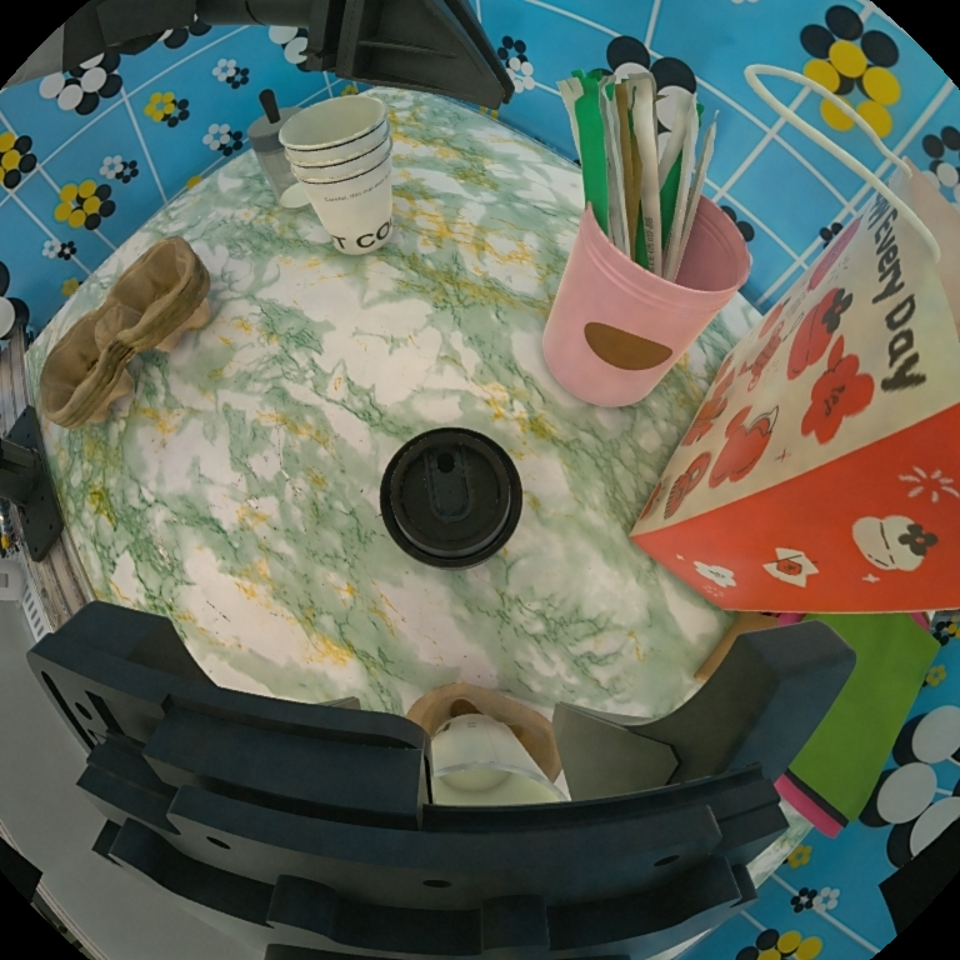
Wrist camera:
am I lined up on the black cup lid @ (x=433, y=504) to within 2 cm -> No.
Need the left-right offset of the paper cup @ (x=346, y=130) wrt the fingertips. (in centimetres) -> left by 10
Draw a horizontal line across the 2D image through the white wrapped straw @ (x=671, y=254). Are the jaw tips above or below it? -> Below.
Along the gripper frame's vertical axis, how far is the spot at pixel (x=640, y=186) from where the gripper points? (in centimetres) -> up by 23
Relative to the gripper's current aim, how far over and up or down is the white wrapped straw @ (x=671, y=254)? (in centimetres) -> right by 14, up by 19
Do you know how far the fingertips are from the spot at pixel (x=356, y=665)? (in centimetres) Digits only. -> 17
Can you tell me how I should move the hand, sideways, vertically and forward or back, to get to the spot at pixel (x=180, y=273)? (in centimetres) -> left by 27, up by 22, forward by 24
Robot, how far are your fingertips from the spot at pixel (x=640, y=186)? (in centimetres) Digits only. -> 29
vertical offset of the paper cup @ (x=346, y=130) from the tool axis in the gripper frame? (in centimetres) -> up by 33
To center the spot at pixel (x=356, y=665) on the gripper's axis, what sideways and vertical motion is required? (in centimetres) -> left by 8, down by 9
